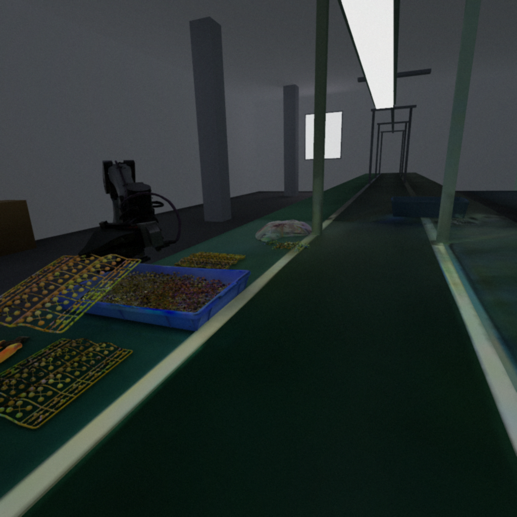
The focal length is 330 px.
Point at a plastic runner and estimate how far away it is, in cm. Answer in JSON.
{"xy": [17, 297], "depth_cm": 57.1}
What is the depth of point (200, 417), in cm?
50.1
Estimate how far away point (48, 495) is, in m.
0.389
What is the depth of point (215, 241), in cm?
170.1
